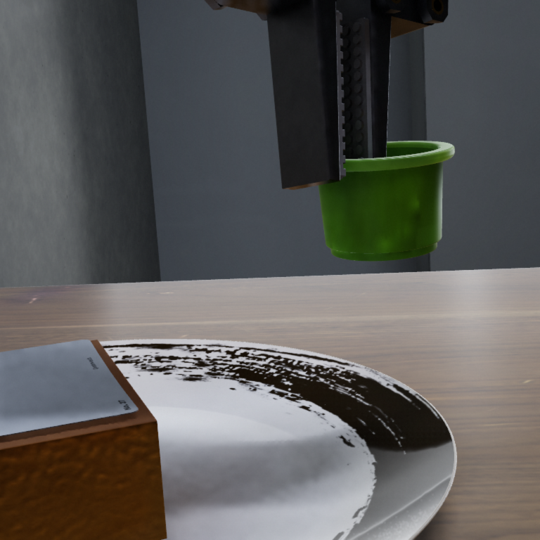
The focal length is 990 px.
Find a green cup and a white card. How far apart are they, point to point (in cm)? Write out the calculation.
Green cup: at (384, 218), depth ≈ 31.9 cm
White card: at (81, 393), depth ≈ 30.8 cm
Offset in the image plane ≈ 11.0 cm
Depth offset = 31.9 - 30.8 = 1.1 cm
Straight-line distance = sqrt(offset in the image plane^2 + depth offset^2) = sqrt(11.0^2 + 1.1^2) = 11.1 cm
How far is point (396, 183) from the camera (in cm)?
31.6
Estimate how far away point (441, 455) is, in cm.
30.8
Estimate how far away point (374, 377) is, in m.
0.384
